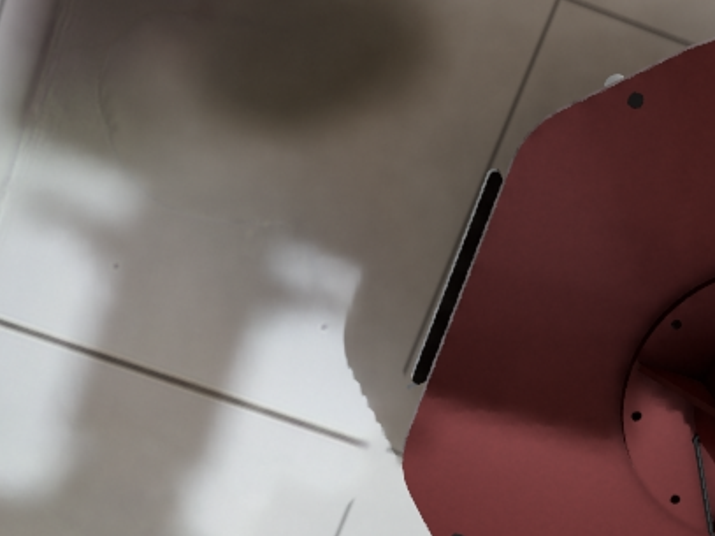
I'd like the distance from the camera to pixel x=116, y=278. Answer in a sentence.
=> The depth of pixel x=116, y=278 is 53.1 inches.
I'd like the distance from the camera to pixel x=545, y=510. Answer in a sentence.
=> The depth of pixel x=545, y=510 is 46.2 inches.
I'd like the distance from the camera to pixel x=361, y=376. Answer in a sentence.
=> The depth of pixel x=361, y=376 is 54.7 inches.
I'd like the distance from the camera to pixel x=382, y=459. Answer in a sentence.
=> The depth of pixel x=382, y=459 is 55.8 inches.
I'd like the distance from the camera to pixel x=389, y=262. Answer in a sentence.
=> The depth of pixel x=389, y=262 is 53.3 inches.
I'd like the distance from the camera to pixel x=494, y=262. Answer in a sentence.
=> The depth of pixel x=494, y=262 is 43.5 inches.
